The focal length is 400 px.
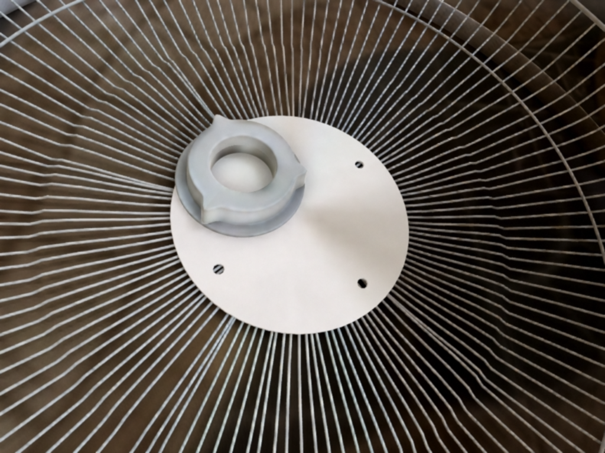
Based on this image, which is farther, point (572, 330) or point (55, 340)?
point (572, 330)

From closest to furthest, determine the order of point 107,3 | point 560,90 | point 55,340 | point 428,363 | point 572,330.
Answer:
point 55,340 → point 428,363 → point 572,330 → point 107,3 → point 560,90

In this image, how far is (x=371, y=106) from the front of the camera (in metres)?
0.258

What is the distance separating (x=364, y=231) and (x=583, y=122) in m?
0.184

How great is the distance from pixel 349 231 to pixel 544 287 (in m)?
0.111

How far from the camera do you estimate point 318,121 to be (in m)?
0.236

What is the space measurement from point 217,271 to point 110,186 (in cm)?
6.9

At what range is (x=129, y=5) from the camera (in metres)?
0.254

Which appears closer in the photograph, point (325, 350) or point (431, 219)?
point (325, 350)

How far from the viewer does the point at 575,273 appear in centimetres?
23.4

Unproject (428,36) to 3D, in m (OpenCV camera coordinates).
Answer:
(0.093, -0.140, 0.298)

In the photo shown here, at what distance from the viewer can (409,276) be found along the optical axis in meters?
0.213

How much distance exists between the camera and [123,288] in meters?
0.183

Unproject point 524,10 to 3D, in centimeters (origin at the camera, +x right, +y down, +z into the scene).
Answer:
(18.4, -17.9, 33.6)

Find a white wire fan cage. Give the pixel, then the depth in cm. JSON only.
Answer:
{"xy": [358, 231], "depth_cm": 21.1}

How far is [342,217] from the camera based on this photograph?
212mm

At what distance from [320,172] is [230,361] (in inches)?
4.22

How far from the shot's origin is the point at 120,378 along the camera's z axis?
167 mm
